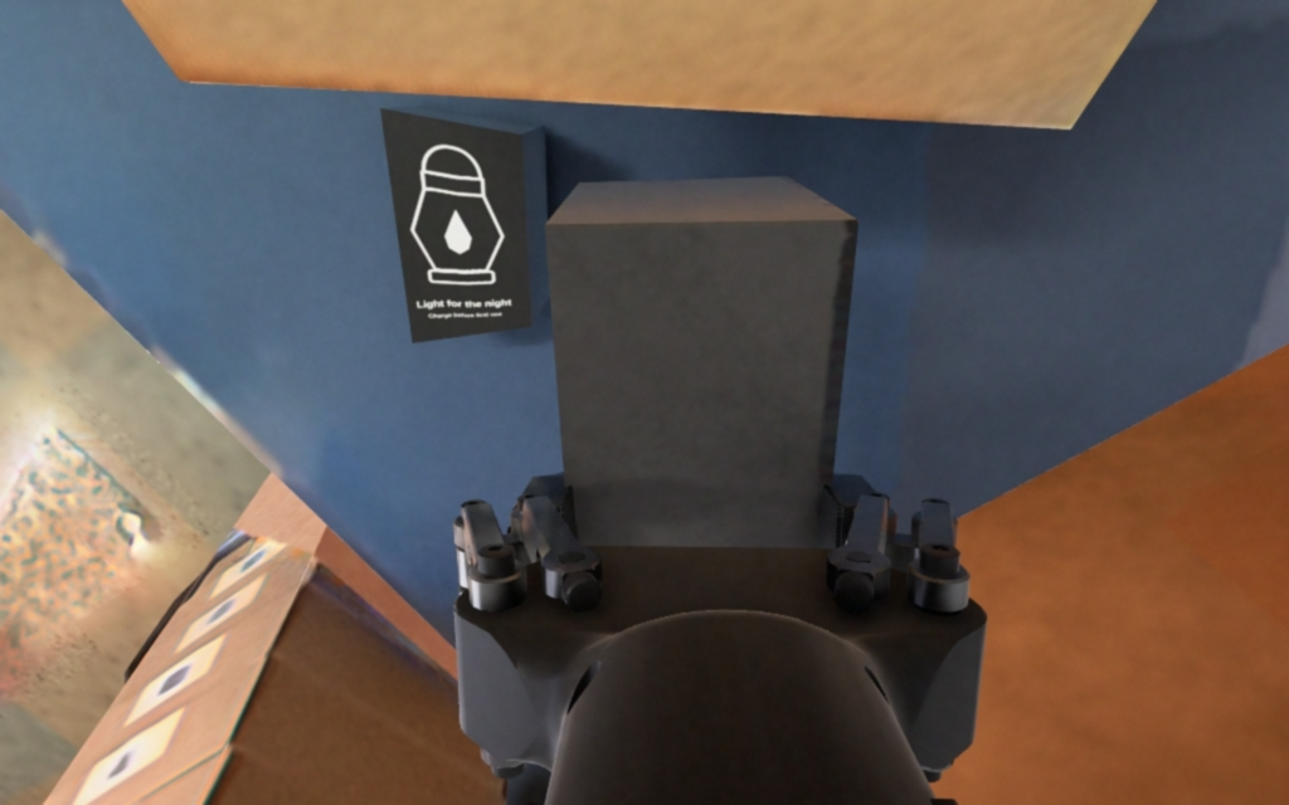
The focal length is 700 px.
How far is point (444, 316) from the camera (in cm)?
40.7
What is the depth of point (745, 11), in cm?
19.0
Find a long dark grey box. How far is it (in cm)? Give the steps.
Pixel: (701, 281)
Edge pixels: (555, 362), (844, 362)
Size in the image = 844 - 555 = 289 px
Physical size ≈ 7.2 cm
Depth = focal length · physical size / size in the image = 700 · 7.2 / 289 = 17.4 cm
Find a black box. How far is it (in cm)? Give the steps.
Pixel: (472, 244)
Edge pixels: (461, 113), (491, 332)
Size in the image = √((491 - 461)² + (332 - 113)²) = 221 px
Physical size ≈ 12.0 cm
Depth = focal length · physical size / size in the image = 700 · 12.0 / 221 = 38.0 cm
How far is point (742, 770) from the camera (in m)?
0.066
